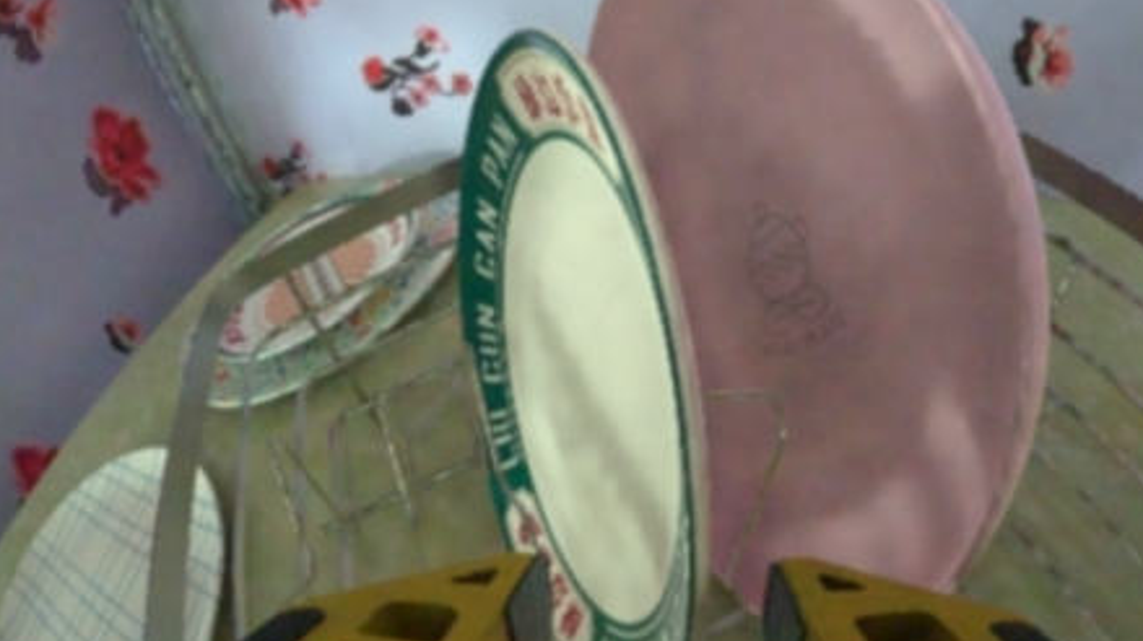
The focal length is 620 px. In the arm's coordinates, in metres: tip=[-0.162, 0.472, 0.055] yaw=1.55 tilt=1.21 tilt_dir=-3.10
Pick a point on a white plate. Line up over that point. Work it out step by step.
White plate: at (614, 483)
Where the gripper would land: (679, 618)
Error right in the image ≈ -0.018 m
Error up in the image ≈ 0.042 m
Image right, in the arm's axes = (cos(yaw), sin(yaw)) = (cos(1.55), sin(1.55)) = (0.021, 1.000)
Image up, in the arm's axes = (-sin(yaw), cos(yaw)) = (-1.000, 0.021)
Move = error right · image right + error up · image up = -0.018 · (0.021, 1.000) + 0.042 · (-1.000, 0.021) = (-0.042, -0.017) m
Target = tip + move = (-0.162, 0.472) + (-0.042, -0.017) = (-0.204, 0.455) m
Distance to move = √((-0.042)² + (-0.017)²) = 0.045 m
Lined up before moving (within 0.02 m)? 0.045 ≥ 0.02, so no
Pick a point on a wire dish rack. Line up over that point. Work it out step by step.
Wire dish rack: at (203, 343)
Where the gripper would land: (679, 618)
Error right in the image ≈ -0.182 m
Error up in the image ≈ 0.098 m
Image right, in the arm's axes = (cos(yaw), sin(yaw)) = (cos(1.55), sin(1.55)) = (0.021, 1.000)
Image up, in the arm's axes = (-sin(yaw), cos(yaw)) = (-1.000, 0.021)
Move = error right · image right + error up · image up = -0.182 · (0.021, 1.000) + 0.098 · (-1.000, 0.021) = (-0.102, -0.180) m
Target = tip + move = (-0.162, 0.472) + (-0.102, -0.180) = (-0.264, 0.292) m
Distance to move = √((-0.102)² + (-0.180)²) = 0.207 m
Lined up before moving (within 0.02 m)? 0.207 ≥ 0.02, so no
